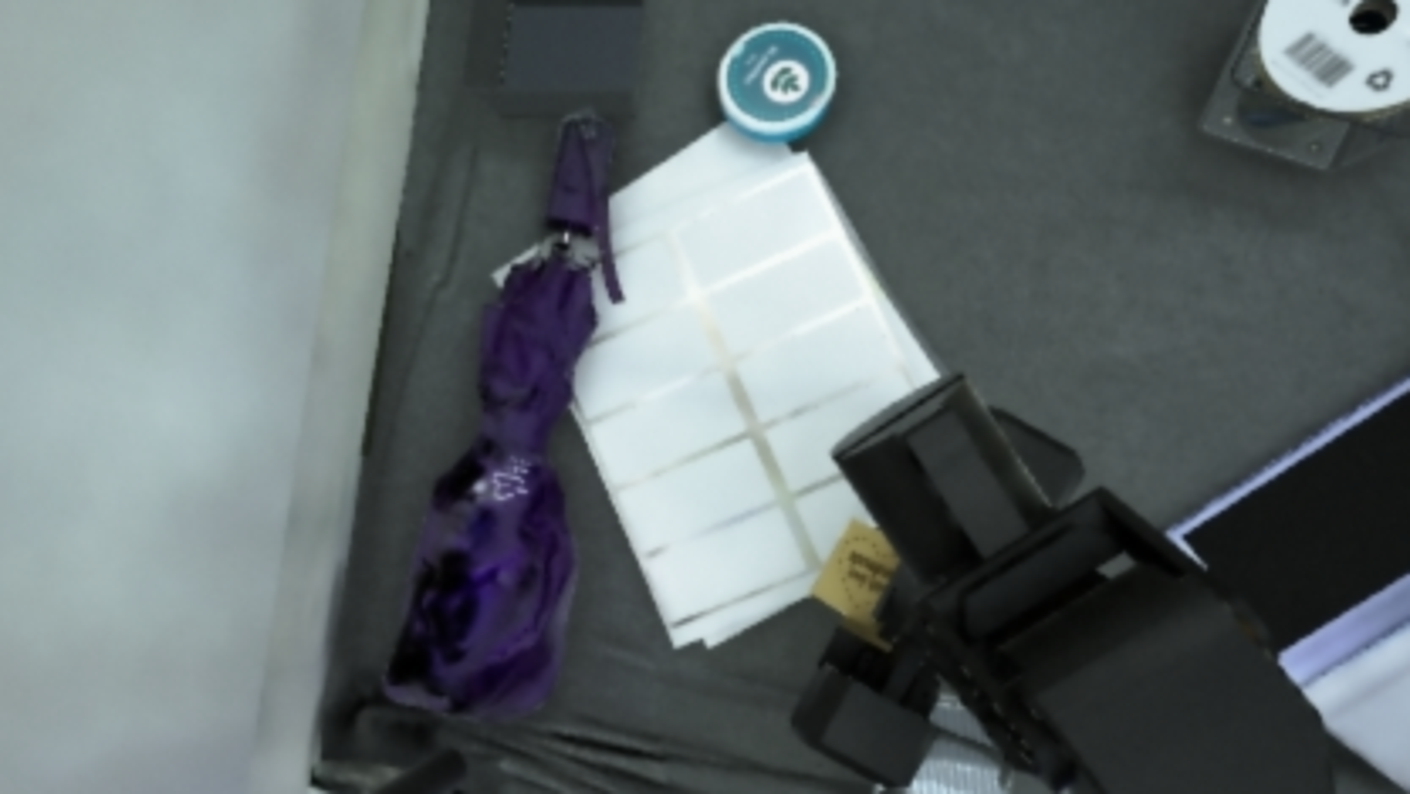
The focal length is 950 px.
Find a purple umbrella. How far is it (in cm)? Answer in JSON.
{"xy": [491, 647], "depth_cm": 57.0}
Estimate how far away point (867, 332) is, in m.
0.628
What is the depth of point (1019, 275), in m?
0.617
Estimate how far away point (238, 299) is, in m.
0.483
